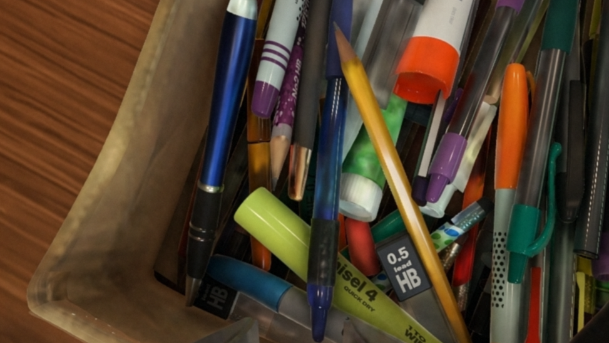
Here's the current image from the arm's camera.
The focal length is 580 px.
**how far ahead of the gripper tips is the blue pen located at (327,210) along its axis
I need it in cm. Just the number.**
8.6

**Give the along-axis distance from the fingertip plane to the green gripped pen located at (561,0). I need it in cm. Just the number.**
14.4

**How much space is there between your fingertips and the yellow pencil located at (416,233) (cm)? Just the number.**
11.3

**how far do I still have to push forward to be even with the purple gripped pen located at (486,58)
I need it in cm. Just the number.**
13.5

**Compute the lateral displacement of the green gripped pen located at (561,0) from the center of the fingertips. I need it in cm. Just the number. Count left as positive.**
-10.0

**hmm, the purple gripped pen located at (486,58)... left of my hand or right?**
right

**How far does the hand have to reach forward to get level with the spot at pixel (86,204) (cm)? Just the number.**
5.5

